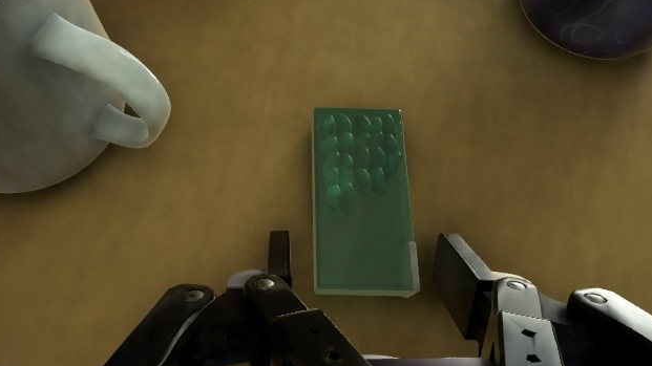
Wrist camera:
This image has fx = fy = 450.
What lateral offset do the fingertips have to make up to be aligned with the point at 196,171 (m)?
0.066m left or so.

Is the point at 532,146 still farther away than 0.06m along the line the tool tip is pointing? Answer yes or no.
no

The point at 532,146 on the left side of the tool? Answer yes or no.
no

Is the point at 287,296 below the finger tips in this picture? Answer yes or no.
Yes.

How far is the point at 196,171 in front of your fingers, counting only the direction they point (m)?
About 0.028m along the axis.

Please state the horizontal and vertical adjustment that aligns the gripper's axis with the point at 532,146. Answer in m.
Move the gripper 0.079m right and 0.032m up.

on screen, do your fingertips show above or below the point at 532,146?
In the frame, the fingertips are below the point at 532,146.

